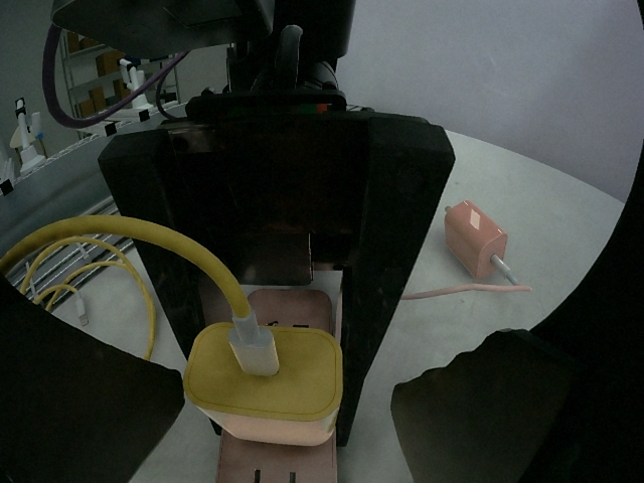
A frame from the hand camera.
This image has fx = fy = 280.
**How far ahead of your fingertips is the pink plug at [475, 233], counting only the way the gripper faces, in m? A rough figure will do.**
0.09 m

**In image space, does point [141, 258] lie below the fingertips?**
no

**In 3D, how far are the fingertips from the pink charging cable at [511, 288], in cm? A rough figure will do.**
11 cm

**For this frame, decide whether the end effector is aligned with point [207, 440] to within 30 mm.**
no

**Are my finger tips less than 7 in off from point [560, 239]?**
no

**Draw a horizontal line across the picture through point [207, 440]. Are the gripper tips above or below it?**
above

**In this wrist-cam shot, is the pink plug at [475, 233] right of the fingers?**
yes

